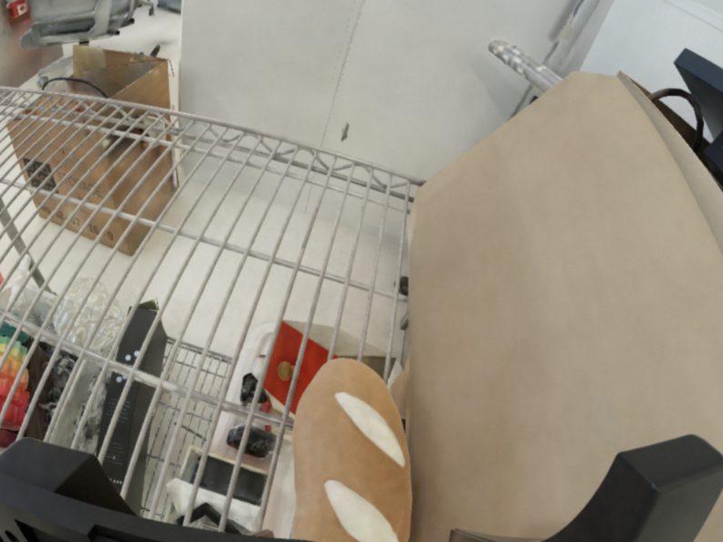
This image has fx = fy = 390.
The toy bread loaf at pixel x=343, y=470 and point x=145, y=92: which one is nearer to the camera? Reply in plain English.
The toy bread loaf at pixel x=343, y=470 is the nearer one.
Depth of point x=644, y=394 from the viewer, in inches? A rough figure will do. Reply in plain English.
I'd estimate 5 inches.
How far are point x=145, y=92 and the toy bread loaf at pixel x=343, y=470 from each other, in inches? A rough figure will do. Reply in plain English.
About 41 inches, straight-line.
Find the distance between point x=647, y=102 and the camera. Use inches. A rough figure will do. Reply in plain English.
About 8 inches.
